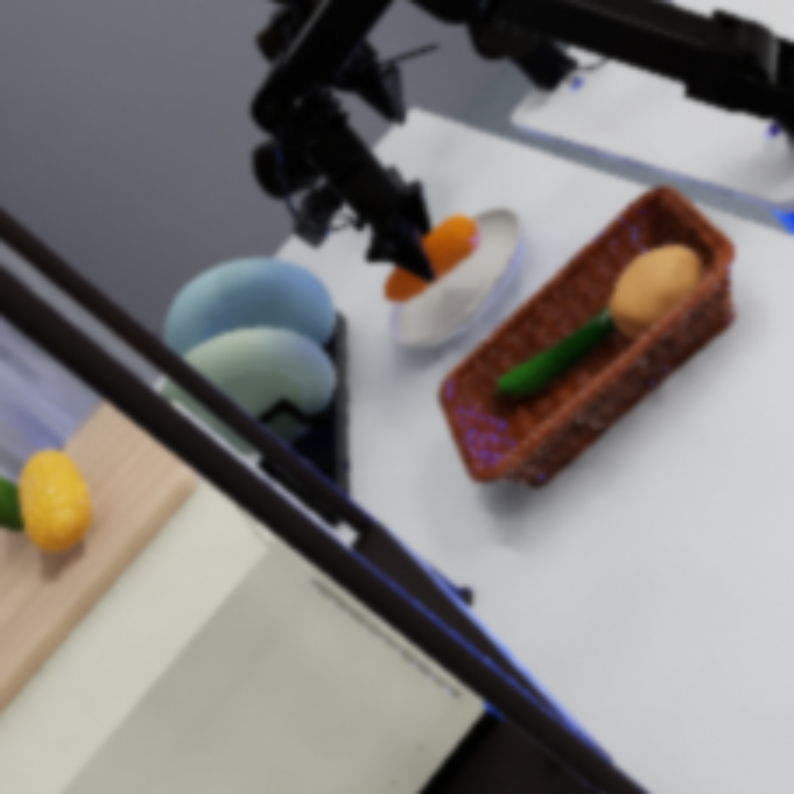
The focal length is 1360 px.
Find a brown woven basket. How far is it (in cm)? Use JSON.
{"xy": [494, 449], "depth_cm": 119.9}
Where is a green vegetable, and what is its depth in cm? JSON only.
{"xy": [585, 341], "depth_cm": 122.3}
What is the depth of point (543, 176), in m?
1.608
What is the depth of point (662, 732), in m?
0.885
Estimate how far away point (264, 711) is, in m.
0.753
